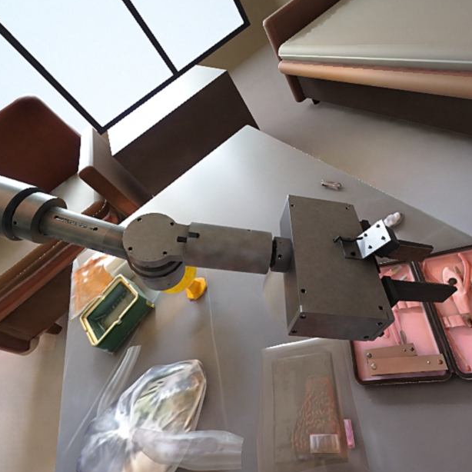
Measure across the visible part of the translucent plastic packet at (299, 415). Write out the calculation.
True size ≈ 12.3 cm
Edge pixels: (258, 424), (355, 405)
Size in pixels = √((355 - 258)² + (424 - 405)²) = 99 px
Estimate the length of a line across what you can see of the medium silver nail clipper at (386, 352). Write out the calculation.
True size ≈ 5.5 cm
Edge pixels: (366, 356), (415, 348)
Size in pixels = √((415 - 366)² + (356 - 348)²) = 50 px
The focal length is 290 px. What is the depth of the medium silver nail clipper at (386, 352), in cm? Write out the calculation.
Distance = focal length × true size / size in pixels = 290 × 5.5 / 50 = 31.9 cm
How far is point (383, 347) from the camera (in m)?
0.340
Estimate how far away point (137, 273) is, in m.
0.286
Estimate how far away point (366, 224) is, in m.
0.330
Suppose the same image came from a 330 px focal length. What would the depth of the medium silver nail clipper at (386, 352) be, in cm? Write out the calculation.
Distance = focal length × true size / size in pixels = 330 × 5.5 / 50 = 36.3 cm
